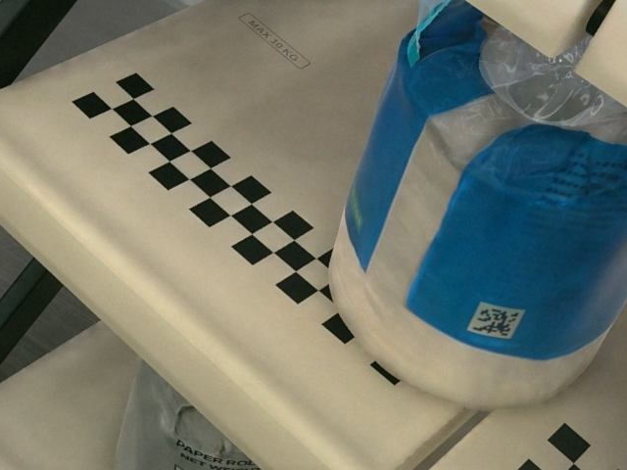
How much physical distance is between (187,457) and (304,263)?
11.2 cm

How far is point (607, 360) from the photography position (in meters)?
0.479

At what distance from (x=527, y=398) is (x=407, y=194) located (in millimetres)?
97

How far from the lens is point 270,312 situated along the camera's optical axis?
18.08 inches

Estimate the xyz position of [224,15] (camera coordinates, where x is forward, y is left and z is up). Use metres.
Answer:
(0.579, 0.042, 0.104)

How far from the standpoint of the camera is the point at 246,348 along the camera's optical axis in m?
0.442

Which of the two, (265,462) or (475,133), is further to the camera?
(265,462)

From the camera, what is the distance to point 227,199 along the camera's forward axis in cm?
49.8

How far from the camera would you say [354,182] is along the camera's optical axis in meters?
0.448

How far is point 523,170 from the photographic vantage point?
1.239 feet

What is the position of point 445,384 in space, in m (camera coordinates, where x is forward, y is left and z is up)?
(0.440, -0.047, -0.054)

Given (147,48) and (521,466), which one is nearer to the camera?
(521,466)

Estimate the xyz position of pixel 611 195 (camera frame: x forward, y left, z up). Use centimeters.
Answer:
(36.8, -8.9, 1.2)

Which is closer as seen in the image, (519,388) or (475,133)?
(475,133)

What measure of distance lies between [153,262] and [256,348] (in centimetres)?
5.3

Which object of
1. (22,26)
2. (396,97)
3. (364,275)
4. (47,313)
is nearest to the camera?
(396,97)

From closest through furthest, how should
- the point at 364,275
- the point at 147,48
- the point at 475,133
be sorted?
the point at 475,133
the point at 364,275
the point at 147,48

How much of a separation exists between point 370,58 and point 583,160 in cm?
22.5

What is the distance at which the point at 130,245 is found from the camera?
46.3 centimetres

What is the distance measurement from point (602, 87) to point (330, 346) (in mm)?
205

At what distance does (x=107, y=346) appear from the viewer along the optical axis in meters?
0.686

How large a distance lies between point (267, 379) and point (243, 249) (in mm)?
68

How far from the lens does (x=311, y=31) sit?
0.587m
